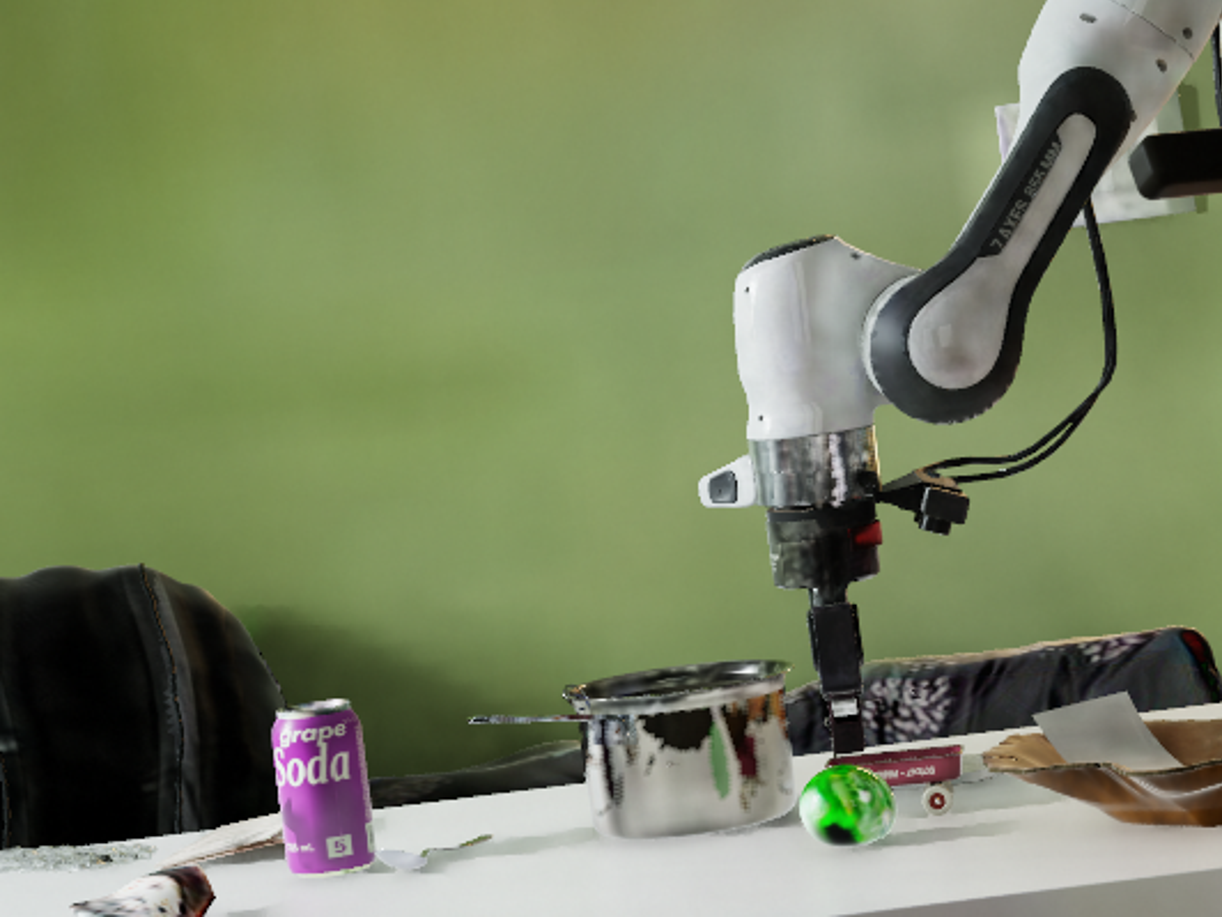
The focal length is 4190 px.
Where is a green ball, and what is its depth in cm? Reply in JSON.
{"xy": [862, 798], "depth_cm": 285.7}
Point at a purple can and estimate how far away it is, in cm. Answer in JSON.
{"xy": [308, 741], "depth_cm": 302.8}
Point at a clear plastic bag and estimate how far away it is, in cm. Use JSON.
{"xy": [122, 853], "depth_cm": 324.1}
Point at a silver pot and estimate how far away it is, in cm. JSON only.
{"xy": [694, 727], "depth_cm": 300.2}
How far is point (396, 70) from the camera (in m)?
3.950
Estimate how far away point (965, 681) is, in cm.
379.7
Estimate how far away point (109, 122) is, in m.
3.956
